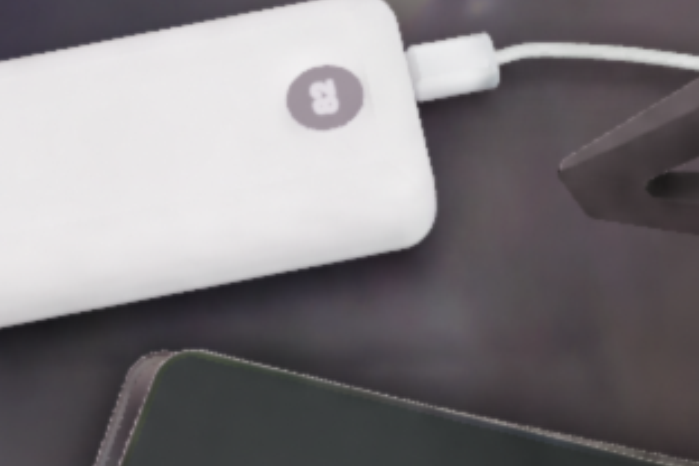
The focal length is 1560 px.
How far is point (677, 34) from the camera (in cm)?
41.2
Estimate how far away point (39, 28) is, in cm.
43.0
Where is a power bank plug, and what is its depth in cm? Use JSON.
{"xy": [458, 59], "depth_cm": 39.1}
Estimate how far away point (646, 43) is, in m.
0.41
